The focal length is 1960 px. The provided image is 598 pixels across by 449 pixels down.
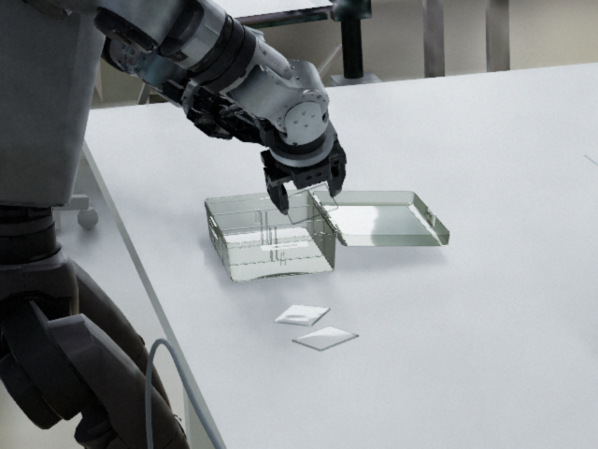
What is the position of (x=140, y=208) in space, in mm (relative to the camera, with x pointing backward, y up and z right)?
(-2263, 19, -183)

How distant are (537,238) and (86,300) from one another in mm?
515

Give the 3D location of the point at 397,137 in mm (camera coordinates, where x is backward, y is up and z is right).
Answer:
(-2501, 110, 126)

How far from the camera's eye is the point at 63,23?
194.5 cm

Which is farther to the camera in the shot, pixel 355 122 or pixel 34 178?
pixel 355 122

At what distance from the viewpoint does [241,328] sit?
1.881 m

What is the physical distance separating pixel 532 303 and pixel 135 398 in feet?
1.381

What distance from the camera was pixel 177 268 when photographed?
2055 millimetres

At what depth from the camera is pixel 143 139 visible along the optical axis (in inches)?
100.19

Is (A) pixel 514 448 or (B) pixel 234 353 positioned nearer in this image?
(A) pixel 514 448

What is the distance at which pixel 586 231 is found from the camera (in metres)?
2.114

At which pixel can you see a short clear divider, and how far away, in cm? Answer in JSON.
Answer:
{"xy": [316, 205], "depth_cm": 199.4}

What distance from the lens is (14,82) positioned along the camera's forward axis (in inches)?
76.88

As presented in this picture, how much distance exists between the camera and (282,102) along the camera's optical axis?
1802 millimetres

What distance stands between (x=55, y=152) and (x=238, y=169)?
44.5cm

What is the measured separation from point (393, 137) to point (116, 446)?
66.3 cm

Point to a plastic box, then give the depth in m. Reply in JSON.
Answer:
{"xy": [380, 221], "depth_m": 2.114}

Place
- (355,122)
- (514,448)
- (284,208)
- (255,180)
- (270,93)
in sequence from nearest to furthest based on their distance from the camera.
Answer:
(514,448) → (270,93) → (284,208) → (255,180) → (355,122)

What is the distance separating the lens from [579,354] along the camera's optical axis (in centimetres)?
178.4
